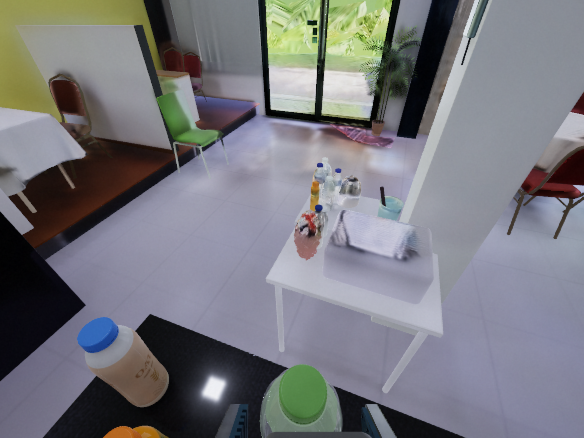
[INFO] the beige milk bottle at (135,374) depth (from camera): 291 mm.
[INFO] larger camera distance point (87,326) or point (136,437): Point (87,326).
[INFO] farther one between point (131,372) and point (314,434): Point (131,372).
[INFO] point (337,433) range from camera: 52 mm.
